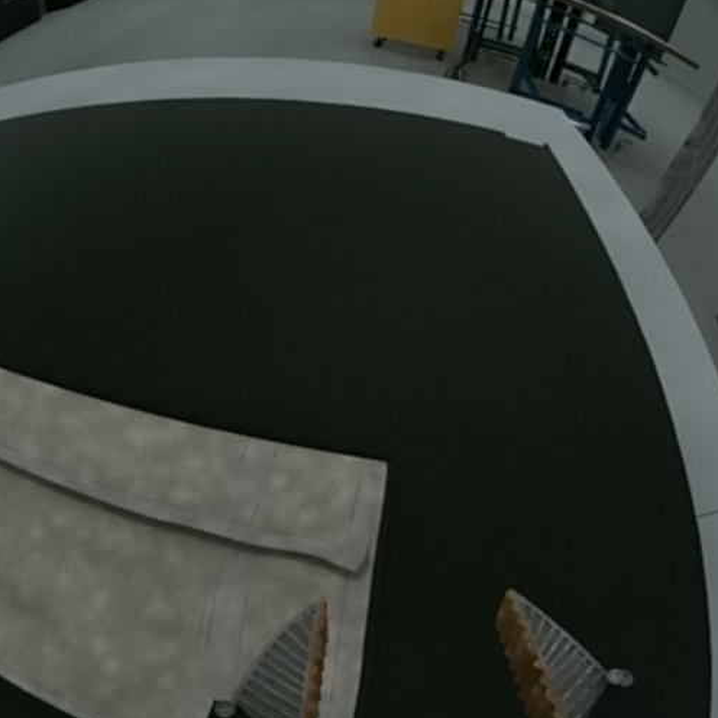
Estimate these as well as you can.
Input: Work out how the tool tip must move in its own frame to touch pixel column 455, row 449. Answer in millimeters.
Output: The hand-frame displacement from the fingertips to pixel column 455, row 449 is 44 millimeters to the right, 23 millimeters down and 167 millimeters forward.
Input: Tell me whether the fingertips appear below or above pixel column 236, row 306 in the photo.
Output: In the photo, the fingertips are below pixel column 236, row 306.
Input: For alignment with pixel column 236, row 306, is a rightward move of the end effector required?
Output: No.
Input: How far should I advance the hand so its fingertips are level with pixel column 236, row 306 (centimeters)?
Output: The remaining forward travel before the fingers are even with pixel column 236, row 306 is 22.6 centimeters.
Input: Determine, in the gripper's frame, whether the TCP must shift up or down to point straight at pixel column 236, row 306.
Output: In gripper coordinates, the vertical direction toward pixel column 236, row 306 is up.
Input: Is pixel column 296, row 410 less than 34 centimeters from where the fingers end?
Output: Yes.
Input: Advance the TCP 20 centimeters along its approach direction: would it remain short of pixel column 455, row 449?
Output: No.
